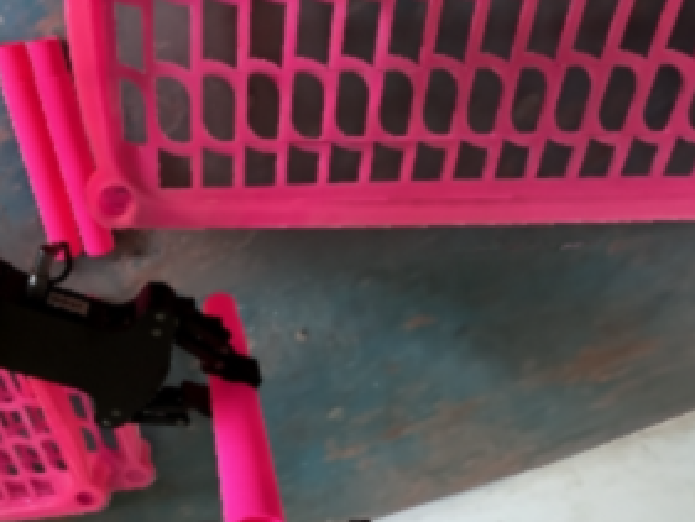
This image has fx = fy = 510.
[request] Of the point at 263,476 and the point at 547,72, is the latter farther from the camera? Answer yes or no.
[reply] Yes.
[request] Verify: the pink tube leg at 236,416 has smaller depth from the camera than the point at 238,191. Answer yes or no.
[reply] Yes.
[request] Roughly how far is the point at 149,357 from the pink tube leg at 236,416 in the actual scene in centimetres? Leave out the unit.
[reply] 5.2
